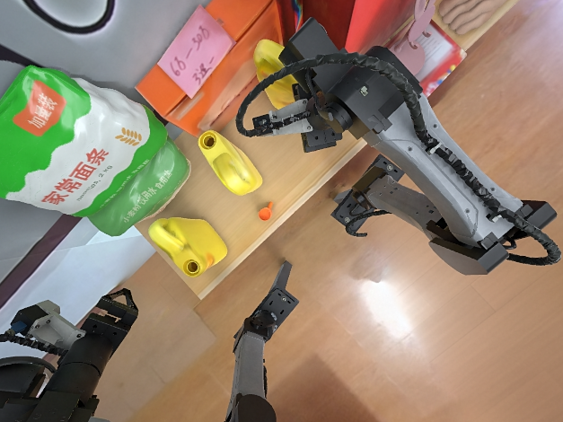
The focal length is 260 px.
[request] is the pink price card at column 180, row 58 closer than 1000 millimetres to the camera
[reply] yep
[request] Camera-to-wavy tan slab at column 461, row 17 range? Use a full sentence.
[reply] The distance from the camera to the wavy tan slab at column 461, row 17 is 671 millimetres.
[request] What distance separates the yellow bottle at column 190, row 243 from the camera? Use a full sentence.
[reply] By my estimate, the yellow bottle at column 190, row 243 is 589 millimetres from the camera.
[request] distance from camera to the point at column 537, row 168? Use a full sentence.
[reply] Relative to the camera, the point at column 537, row 168 sits at a depth of 1318 millimetres.
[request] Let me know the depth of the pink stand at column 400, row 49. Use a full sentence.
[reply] From the lens, the pink stand at column 400, row 49 is about 700 millimetres away.
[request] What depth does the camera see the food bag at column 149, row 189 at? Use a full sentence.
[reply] The distance from the camera to the food bag at column 149, row 189 is 593 millimetres.
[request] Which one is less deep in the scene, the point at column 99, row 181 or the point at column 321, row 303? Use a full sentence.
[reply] When the point at column 99, row 181 and the point at column 321, row 303 are compared by distance to the camera, the closer is the point at column 99, row 181.
